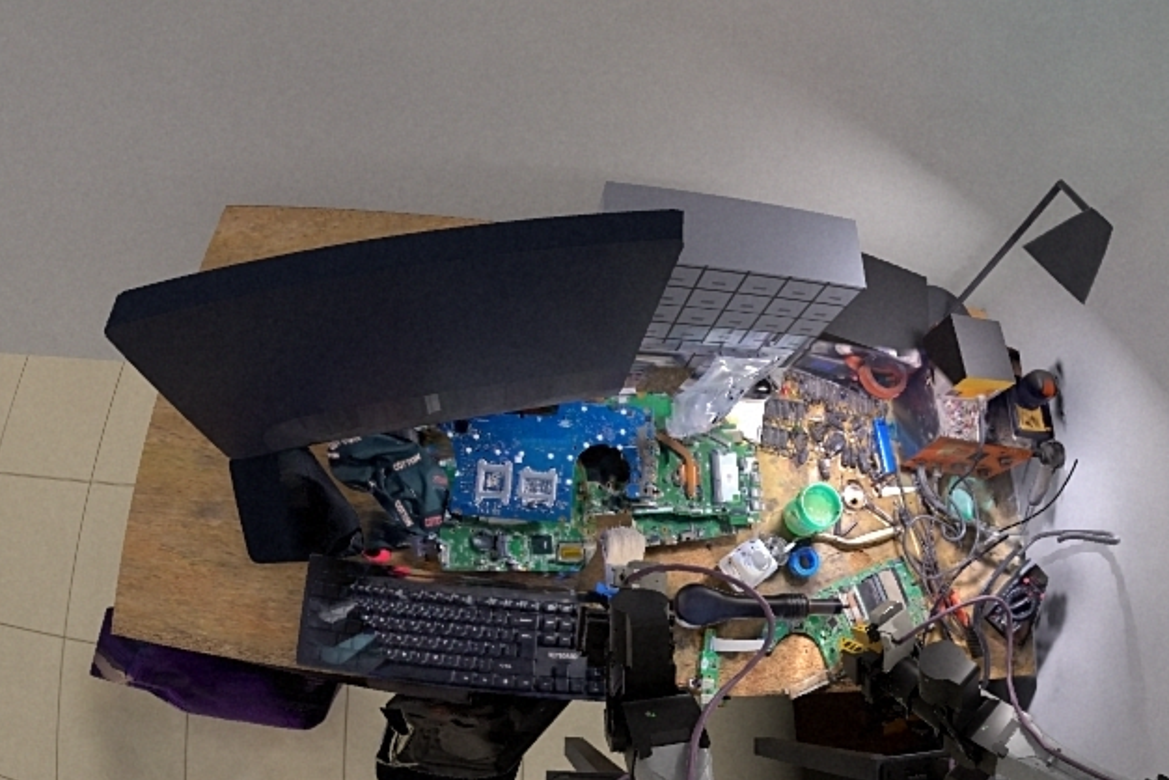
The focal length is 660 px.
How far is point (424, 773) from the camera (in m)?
1.28
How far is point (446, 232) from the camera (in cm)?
48.4
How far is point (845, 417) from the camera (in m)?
1.01
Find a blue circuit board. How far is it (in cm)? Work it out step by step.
Position in the image: (515, 458)
Edge pixels: (544, 412), (560, 522)
Apparent size = sqrt((560 - 544)**2 + (522 - 412)**2) = 111 px
Real size ~ 14.7 cm
Depth = focal length * real size / apparent size = 660 * 14.7 / 111 = 87.4 cm
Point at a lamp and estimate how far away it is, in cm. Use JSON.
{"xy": [1059, 249], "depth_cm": 64.2}
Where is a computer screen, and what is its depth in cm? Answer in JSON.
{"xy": [435, 351], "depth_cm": 60.4}
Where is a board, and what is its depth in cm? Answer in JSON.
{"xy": [705, 478], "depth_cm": 88.8}
